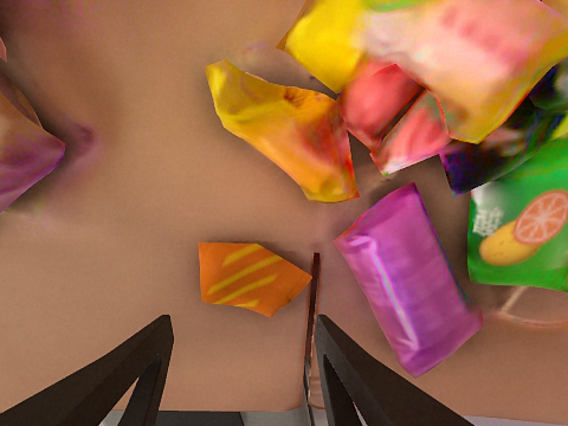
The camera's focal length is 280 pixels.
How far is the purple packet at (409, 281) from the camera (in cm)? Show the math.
Physical span ~ 3.8 cm
Endpoints: (369, 303), (448, 261)
Span in the image = sqrt((448 - 369)**2 + (303 - 261)**2) = 89 px
Depth = focal length * physical span / span in the image = 280 * 3.8 / 89 = 12.0 cm
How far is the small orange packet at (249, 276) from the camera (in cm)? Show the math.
Physical span ~ 4.7 cm
Endpoints: (200, 265), (301, 289)
Span in the image = sqrt((301 - 200)**2 + (289 - 265)**2) = 104 px
Depth = focal length * physical span / span in the image = 280 * 4.7 / 104 = 12.7 cm
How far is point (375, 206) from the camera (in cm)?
11.2
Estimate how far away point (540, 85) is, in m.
0.083
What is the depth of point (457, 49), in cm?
7.1
